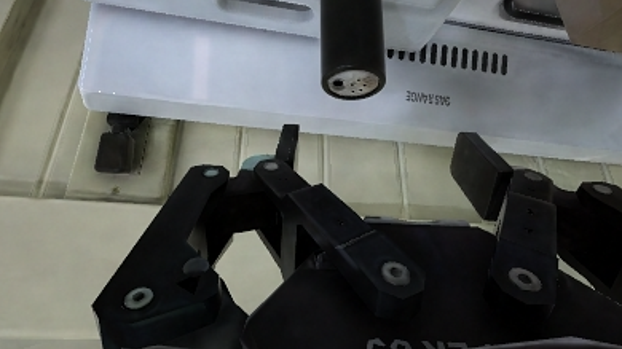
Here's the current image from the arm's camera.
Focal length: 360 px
Measure the sideways offset of the black cylinder shaker at pixel (340, 2) from the jaws. I need it in meters.
left by 0.013 meters
How far does the TCP still need to travel forward to reach the level of the black power plug at pixel (118, 141)?
Options: 0.118 meters | 1.219 meters | 0.560 meters | 0.257 meters
0.118 meters
How far must the end effector move forward until its tips are level with the black cylinder shaker at pixel (340, 2)?
Options: 0.138 meters | 0.069 meters
0.069 meters
Compared with the jaws, is the black power plug at pixel (118, 141) on the left or the right?
Options: left | right
left
How far up or down in the gripper frame must the TCP shift to be aligned with the black cylinder shaker at pixel (340, 2)?
Options: down by 0.056 meters | up by 0.056 meters
up by 0.056 meters
To aim straight at the black power plug at pixel (118, 141), how far up or down in the gripper's frame should the gripper travel?
Options: up by 0.058 meters | down by 0.058 meters
down by 0.058 meters
